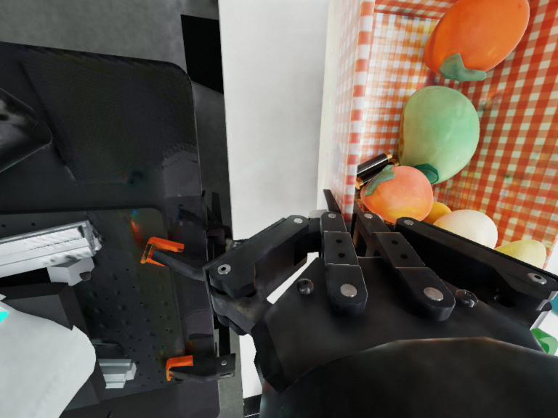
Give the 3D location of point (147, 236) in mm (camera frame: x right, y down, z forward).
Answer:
(-159, 33, 284)

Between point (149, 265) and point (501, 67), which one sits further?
point (149, 265)

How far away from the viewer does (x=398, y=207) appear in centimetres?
18.5

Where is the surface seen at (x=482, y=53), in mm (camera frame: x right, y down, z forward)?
(135, -103, 156)

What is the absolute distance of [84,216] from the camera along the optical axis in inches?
10.23

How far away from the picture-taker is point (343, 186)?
12.9 centimetres

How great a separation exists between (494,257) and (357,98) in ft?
0.290

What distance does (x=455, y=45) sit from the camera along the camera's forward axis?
0.158m

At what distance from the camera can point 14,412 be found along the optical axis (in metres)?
0.187

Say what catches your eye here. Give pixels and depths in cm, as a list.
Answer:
- green toy fruit (438, 131): 18.1 cm
- orange-red toy fruit (491, 22): 14.6 cm
- battery (371, 164): 21.9 cm

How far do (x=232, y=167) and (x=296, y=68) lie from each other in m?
0.113

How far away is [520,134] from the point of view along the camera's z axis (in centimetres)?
18.7

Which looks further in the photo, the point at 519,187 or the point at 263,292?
the point at 519,187

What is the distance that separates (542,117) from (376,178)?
122 millimetres

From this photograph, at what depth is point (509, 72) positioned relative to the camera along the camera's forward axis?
0.189 metres

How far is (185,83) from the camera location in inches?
9.78

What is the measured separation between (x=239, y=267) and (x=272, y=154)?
176mm

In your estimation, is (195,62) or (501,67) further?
(195,62)
